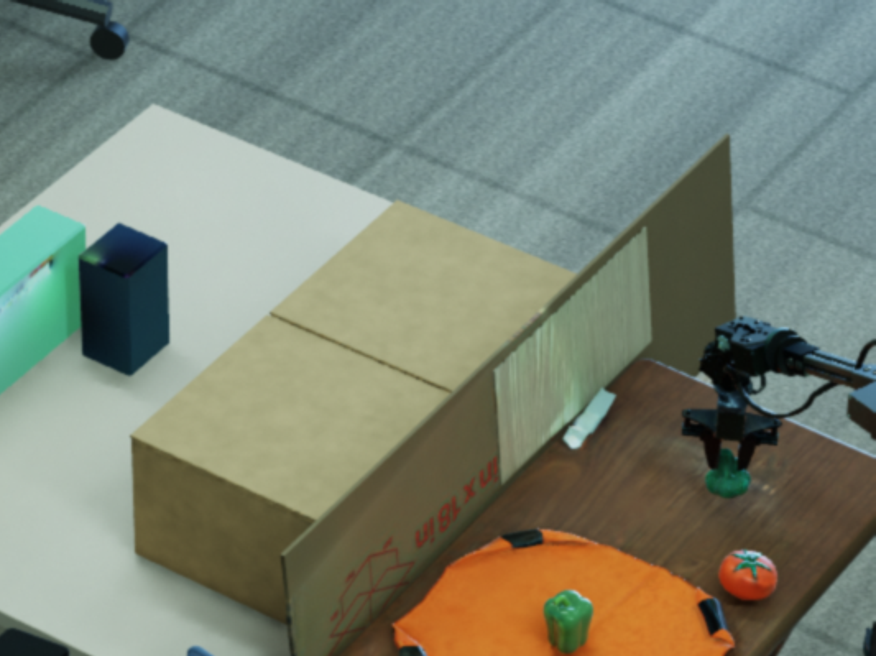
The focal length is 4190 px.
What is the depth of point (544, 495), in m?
4.409
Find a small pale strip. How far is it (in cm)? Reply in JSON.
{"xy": [580, 429], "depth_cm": 448.7}
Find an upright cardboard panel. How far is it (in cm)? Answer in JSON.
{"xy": [668, 258], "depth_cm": 459.7}
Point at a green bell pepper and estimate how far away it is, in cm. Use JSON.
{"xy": [564, 620], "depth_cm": 417.7}
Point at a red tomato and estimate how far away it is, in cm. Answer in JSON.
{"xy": [746, 581], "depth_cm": 424.6}
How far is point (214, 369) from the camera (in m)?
4.483
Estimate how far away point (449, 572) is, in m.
4.306
